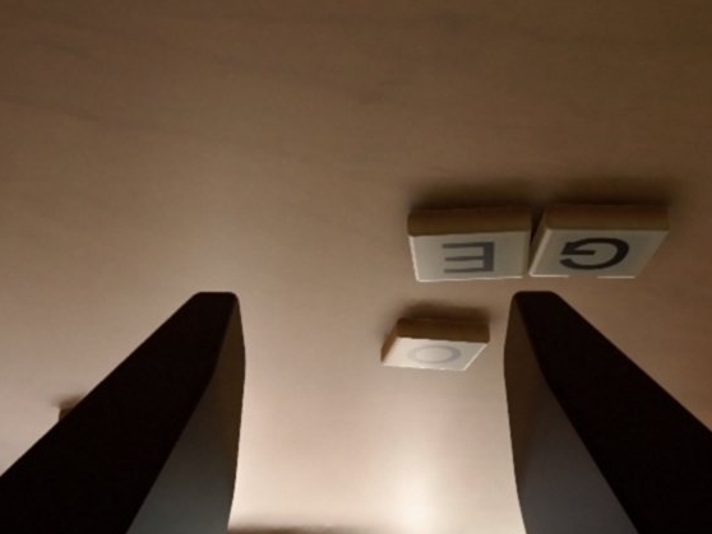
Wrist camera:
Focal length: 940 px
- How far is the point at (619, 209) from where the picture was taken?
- I'd say 140 mm.
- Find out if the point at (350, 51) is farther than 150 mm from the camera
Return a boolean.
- False
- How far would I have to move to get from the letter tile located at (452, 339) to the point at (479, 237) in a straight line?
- About 45 mm apart.
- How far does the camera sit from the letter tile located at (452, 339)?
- Approximately 183 mm.
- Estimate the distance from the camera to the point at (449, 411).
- Depth: 242 mm.
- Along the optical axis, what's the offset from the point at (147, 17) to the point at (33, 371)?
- Around 112 mm deeper.
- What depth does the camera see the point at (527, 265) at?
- The point at (527, 265) sits about 155 mm away.
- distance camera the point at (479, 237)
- Depth: 143 mm.
